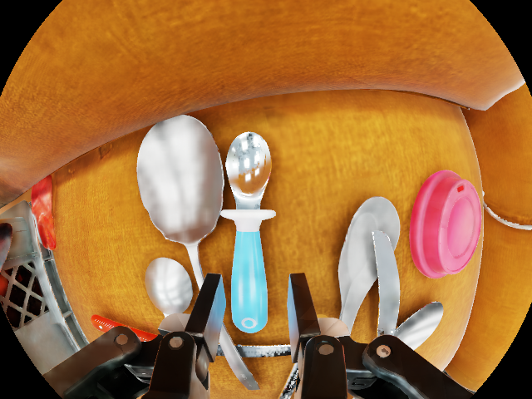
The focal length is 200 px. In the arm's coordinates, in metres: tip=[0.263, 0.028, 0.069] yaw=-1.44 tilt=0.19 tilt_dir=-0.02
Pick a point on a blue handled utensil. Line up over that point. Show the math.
Blue handled utensil: pixel (253, 176)
Going straight down, the gripper lands at: (257, 272)
Error right in the image ≈ -0.002 m
Error up in the image ≈ 0.057 m
Image right, in the arm's axes = (cos(yaw), sin(yaw)) = (cos(-1.44), sin(-1.44)) = (0.130, -0.991)
Image up, in the arm's axes = (-sin(yaw), cos(yaw)) = (0.991, 0.130)
Move = error right × image right + error up × image up = -0.002 × (0.130, -0.991) + 0.057 × (0.991, 0.130) = (0.056, 0.009) m
Target = tip + move = (0.263, 0.028) + (0.056, 0.009) = (0.319, 0.037) m
Distance to move = √(0.056² + 0.009²) = 0.057 m
Lined up before moving (within 0.02 m)? 0.057 ≥ 0.02, so no
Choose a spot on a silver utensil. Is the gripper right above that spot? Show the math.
Silver utensil: pixel (189, 151)
Going straight down, the gripper lands at: (257, 272)
Error right in the image ≈ -0.044 m
Error up in the image ≈ 0.074 m
Image right, in the arm's axes = (cos(yaw), sin(yaw)) = (cos(-1.44), sin(-1.44)) = (0.130, -0.991)
Image up, in the arm's axes = (-sin(yaw), cos(yaw)) = (0.991, 0.130)
Move = error right × image right + error up × image up = -0.044 × (0.130, -0.991) + 0.074 × (0.991, 0.130) = (0.068, 0.053) m
Target = tip + move = (0.263, 0.028) + (0.068, 0.053) = (0.331, 0.081) m
Distance to move = √(0.068² + 0.053²) = 0.086 m
Lined up (within 0.02 m)? 0.086 ≥ 0.02, so no
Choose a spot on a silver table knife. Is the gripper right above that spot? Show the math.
Silver table knife: pixel (391, 285)
Going straight down, the gripper lands at: (257, 272)
Error right in the image ≈ 0.093 m
Error up in the image ≈ -0.016 m
Image right, in the arm's axes = (cos(yaw), sin(yaw)) = (cos(-1.44), sin(-1.44)) = (0.130, -0.991)
Image up, in the arm's axes = (-sin(yaw), cos(yaw)) = (0.991, 0.130)
Move = error right × image right + error up × image up = 0.093 × (0.130, -0.991) + (-0.016) × (0.991, 0.130) = (-0.004, -0.094) m
Target = tip + move = (0.263, 0.028) + (-0.004, -0.094) = (0.259, -0.066) m
Distance to move = √((-0.004)² + (-0.094)²) = 0.094 m
Lined up (within 0.02 m)? 0.094 ≥ 0.02, so no
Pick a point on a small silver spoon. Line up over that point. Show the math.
Small silver spoon: pixel (168, 283)
Going straight down, the gripper lands at: (257, 272)
Error right in the image ≈ -0.062 m
Error up in the image ≈ -0.014 m
Image right, in the arm's axes = (cos(yaw), sin(yaw)) = (cos(-1.44), sin(-1.44)) = (0.130, -0.991)
Image up, in the arm's axes = (-sin(yaw), cos(yaw)) = (0.991, 0.130)
Move = error right × image right + error up × image up = -0.062 × (0.130, -0.991) + (-0.014) × (0.991, 0.130) = (-0.022, 0.060) m
Target = tip + move = (0.263, 0.028) + (-0.022, 0.060) = (0.241, 0.088) m
Distance to move = √((-0.022)² + 0.060²) = 0.064 m
Lined up before moving (within 0.02 m)? 0.064 ≥ 0.02, so no
